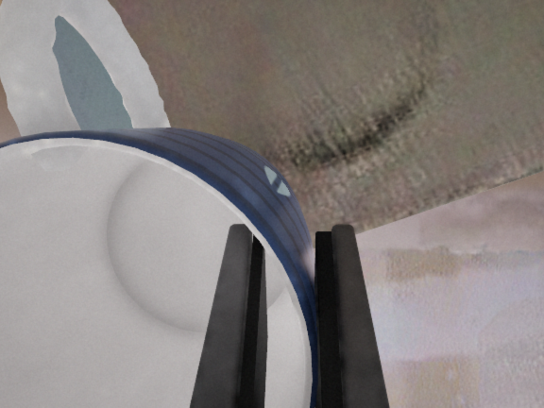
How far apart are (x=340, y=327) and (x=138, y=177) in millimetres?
107

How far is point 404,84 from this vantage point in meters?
0.215

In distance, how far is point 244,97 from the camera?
224mm

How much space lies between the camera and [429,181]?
8.64 inches

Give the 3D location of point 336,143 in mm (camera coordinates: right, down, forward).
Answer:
(21, -20, 222)

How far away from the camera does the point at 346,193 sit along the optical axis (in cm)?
22.4

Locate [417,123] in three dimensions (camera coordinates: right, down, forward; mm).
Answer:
(46, -26, 217)

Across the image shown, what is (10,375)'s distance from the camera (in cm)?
15.5

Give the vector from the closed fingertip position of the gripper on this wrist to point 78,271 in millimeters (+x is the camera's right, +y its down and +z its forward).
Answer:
(-57, 2, 52)

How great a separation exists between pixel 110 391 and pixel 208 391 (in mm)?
85

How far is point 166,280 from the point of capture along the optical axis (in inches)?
8.03

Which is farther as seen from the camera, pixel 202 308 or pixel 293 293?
pixel 202 308

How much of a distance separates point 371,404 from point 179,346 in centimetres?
11.2

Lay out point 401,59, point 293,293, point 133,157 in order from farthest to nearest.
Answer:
point 401,59, point 133,157, point 293,293

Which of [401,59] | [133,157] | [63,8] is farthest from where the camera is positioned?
[401,59]

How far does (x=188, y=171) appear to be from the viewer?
108 millimetres

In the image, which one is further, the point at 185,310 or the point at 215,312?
the point at 185,310

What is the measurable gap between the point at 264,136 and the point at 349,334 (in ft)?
0.416

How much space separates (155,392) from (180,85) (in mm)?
99

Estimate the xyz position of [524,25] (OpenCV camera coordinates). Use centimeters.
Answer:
(7.7, -5.4, 20.7)

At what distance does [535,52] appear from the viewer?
0.681ft

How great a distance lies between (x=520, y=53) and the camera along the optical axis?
20.8 cm

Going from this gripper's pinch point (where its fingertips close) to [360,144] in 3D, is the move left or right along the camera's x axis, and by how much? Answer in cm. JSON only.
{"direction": "right", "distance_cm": 2.4}

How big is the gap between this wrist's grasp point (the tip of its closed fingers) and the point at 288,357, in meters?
0.029

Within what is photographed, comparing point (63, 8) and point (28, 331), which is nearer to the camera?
point (63, 8)

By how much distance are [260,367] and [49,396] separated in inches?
2.69

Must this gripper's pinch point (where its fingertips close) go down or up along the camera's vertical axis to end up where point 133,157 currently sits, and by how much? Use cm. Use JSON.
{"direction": "up", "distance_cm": 2.9}
